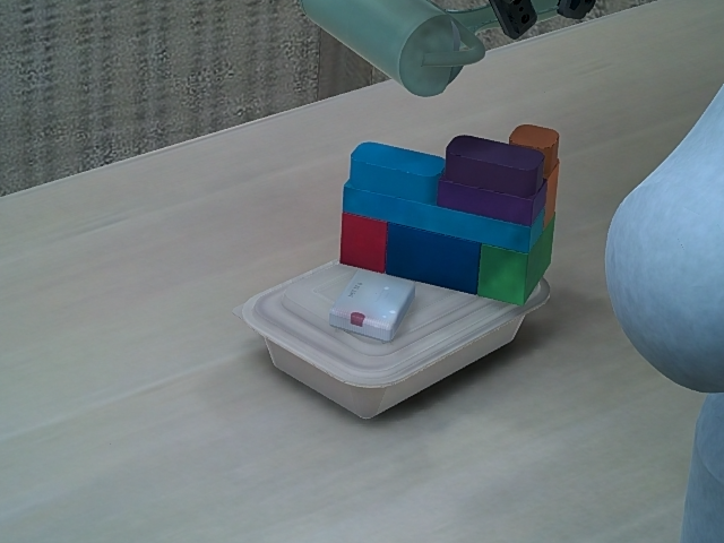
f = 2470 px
Prompt: Find the depth of the colourful toy block tower at (422, 206). [m]
Response: 1.57

Prompt: I'd like to know which is nearer the camera: the surface at (447, 200) or the surface at (171, 119).
Response: surface at (447, 200)

Prompt: If I'm looking through this camera, how far away is the beige lidded food container at (348, 393) (m)?
Response: 1.54

